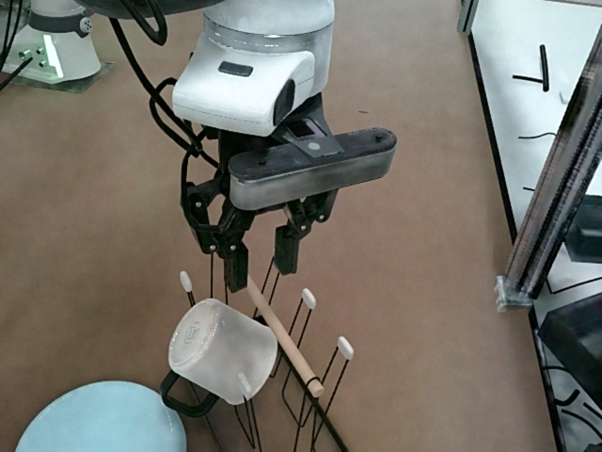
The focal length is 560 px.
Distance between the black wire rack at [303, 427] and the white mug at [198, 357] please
About 0.19 meters.
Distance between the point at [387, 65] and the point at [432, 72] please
About 0.12 meters.
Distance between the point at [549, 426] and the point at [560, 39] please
About 1.50 meters.
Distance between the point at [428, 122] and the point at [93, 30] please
About 0.96 meters.
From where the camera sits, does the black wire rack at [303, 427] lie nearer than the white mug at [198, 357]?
No.
